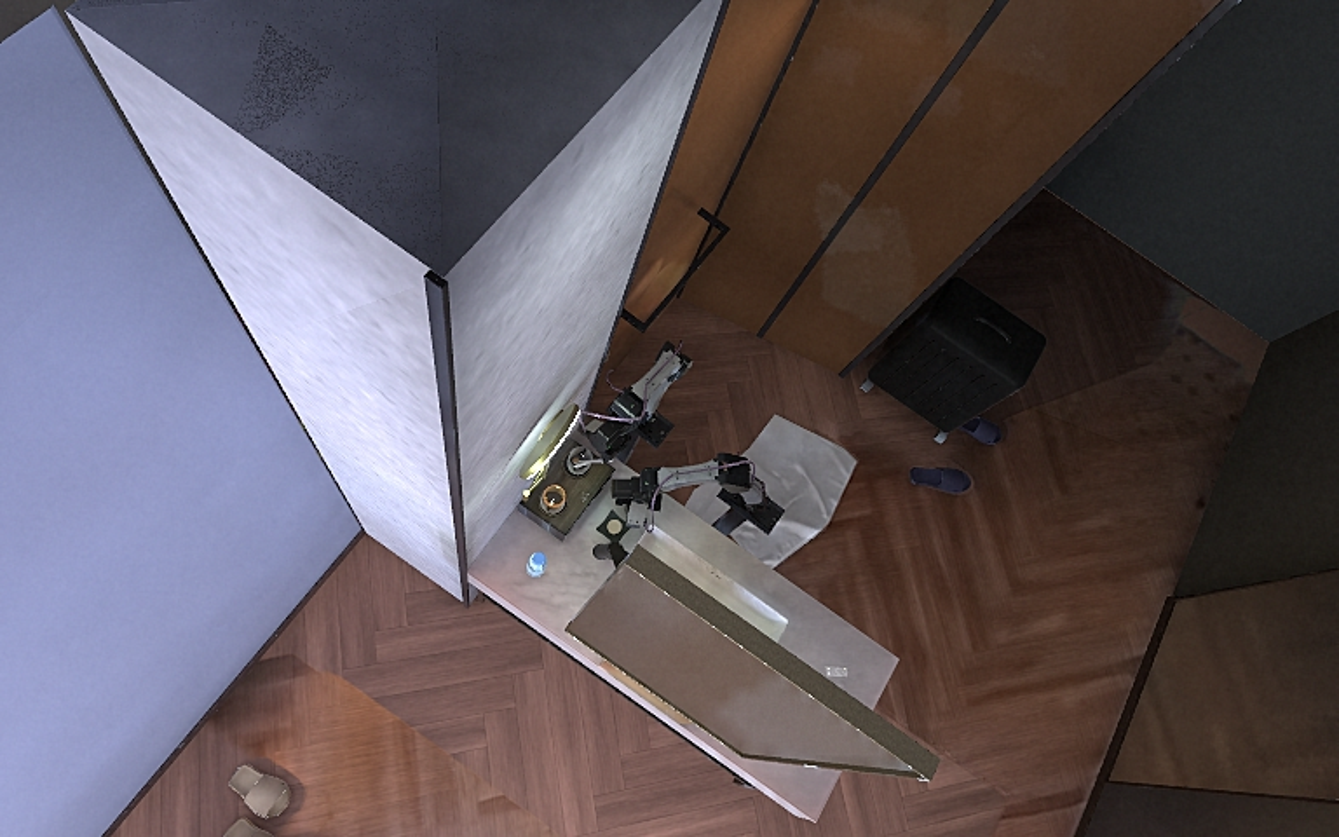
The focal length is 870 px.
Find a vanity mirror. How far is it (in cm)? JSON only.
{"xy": [713, 644], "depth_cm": 152.8}
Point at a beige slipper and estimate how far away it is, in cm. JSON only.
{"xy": [264, 794], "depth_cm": 293.8}
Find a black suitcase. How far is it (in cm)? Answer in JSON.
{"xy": [958, 342], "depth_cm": 339.8}
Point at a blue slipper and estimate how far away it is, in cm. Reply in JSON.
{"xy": [935, 478], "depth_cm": 391.3}
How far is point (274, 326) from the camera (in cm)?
149.5
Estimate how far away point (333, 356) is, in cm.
142.1
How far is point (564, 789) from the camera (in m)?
3.195
